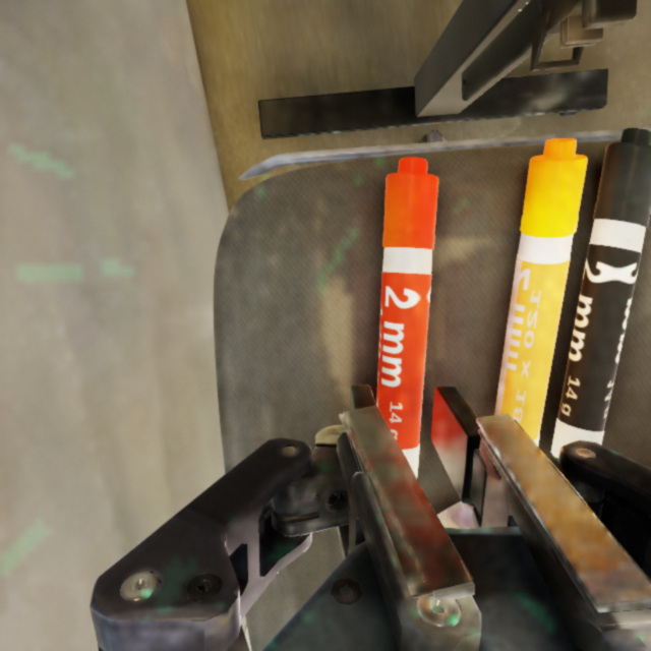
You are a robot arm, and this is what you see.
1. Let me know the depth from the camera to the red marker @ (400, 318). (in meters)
about 0.167m
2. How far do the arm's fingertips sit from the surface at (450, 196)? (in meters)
about 0.079m
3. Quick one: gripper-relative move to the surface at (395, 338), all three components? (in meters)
0.002m to the left, then 0.025m up, then 0.007m forward
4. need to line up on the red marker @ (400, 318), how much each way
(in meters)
0.001m to the left, then 0.033m up
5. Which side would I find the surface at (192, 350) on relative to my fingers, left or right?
left
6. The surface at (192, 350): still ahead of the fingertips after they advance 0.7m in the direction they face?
nope
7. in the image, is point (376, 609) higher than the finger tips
nope
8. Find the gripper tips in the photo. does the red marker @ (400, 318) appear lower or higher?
higher
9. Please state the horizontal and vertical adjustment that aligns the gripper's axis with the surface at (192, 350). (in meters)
0.178m to the left, then 0.102m down
